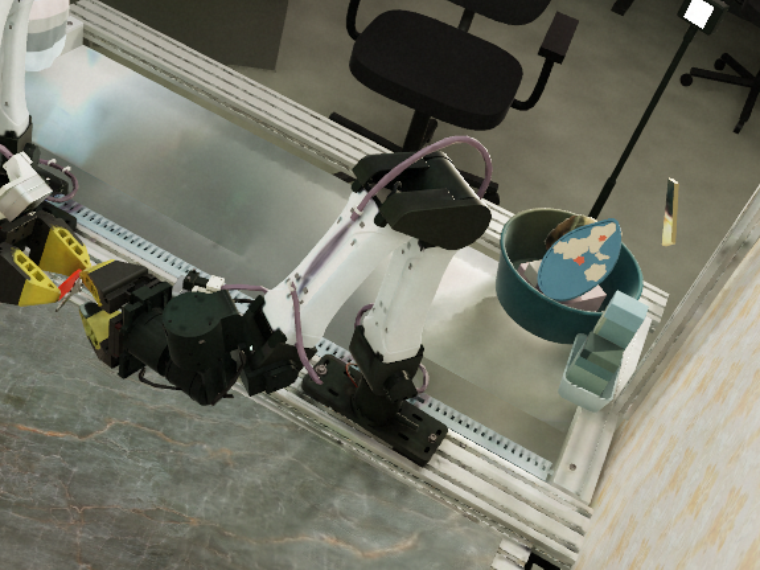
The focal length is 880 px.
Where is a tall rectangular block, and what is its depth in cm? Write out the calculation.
Pixel: (613, 328)
Endpoints: (610, 341), (633, 297)
Span in pixels = √((633 - 610)² + (341 - 297)²) = 50 px
True span ≈ 7.3 cm
Distance from the camera = focal length · true span / span in pixels = 880 · 7.3 / 50 = 128.5 cm
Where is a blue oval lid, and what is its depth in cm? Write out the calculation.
Pixel: (558, 275)
Endpoints: (538, 282), (621, 241)
Span in pixels = √((621 - 538)² + (282 - 241)²) = 93 px
True span ≈ 14.1 cm
Distance from the camera = focal length · true span / span in pixels = 880 · 14.1 / 93 = 133.4 cm
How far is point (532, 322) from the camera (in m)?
1.380
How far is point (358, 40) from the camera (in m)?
2.512
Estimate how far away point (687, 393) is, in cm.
98.1
